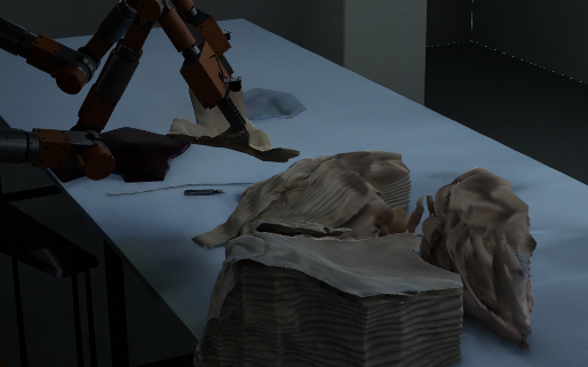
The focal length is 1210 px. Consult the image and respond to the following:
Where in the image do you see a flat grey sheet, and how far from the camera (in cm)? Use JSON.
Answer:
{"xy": [261, 106], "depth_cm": 373.8}

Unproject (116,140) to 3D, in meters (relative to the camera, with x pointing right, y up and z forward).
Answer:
(-0.507, 0.124, 3.442)

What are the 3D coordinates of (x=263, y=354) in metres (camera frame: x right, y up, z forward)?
(-0.054, -0.308, 2.167)

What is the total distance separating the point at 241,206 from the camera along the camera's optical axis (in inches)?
111.48

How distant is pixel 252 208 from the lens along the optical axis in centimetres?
282.1

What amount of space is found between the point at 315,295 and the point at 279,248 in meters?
0.128

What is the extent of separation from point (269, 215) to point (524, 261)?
2.369ft

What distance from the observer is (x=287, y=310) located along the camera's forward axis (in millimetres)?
2133

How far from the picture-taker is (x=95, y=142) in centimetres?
231.9

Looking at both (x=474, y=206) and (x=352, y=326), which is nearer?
(x=352, y=326)

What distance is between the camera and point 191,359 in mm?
3467

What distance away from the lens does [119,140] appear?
3.431 metres

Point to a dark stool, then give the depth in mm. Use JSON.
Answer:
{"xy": [39, 249], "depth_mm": 3291}

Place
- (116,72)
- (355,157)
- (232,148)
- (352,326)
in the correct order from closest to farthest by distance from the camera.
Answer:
1. (352,326)
2. (116,72)
3. (232,148)
4. (355,157)

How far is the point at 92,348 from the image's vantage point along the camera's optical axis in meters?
3.334

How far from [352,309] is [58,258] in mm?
1353

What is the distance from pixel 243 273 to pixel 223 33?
0.788 metres

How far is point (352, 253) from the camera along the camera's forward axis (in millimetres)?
2355

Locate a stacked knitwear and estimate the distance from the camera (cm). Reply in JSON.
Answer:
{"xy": [280, 353], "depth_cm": 215.9}

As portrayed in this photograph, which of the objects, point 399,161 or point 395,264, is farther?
point 399,161
